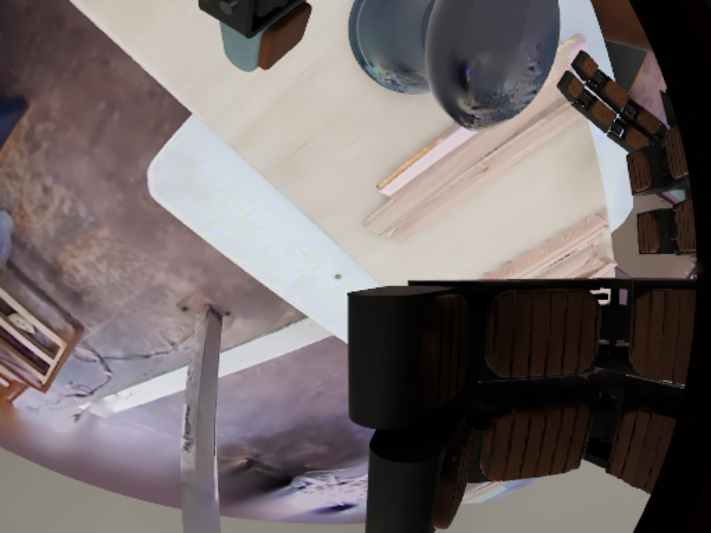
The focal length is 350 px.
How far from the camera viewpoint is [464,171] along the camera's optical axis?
0.331 metres

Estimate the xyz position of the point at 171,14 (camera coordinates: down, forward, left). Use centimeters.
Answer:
(-20.1, 20.0, 14.7)

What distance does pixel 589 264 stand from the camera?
470mm

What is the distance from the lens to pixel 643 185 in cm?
11.3

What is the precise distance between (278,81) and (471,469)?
291 millimetres

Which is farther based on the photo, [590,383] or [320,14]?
[320,14]

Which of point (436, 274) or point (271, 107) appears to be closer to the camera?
point (271, 107)

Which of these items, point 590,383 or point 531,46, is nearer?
point 590,383

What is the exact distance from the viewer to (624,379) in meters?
0.066

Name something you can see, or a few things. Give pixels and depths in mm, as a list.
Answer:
- wooden strip [579, 258]: 427 mm

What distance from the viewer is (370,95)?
0.280m

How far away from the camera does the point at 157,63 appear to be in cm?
22.1

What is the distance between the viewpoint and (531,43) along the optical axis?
0.136 m

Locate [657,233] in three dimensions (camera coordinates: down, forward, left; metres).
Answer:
(-0.014, 0.108, -0.128)

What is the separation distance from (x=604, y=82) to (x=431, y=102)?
17.9cm

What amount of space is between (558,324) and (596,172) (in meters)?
0.448

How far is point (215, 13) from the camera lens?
62mm

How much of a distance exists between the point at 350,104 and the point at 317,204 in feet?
0.339
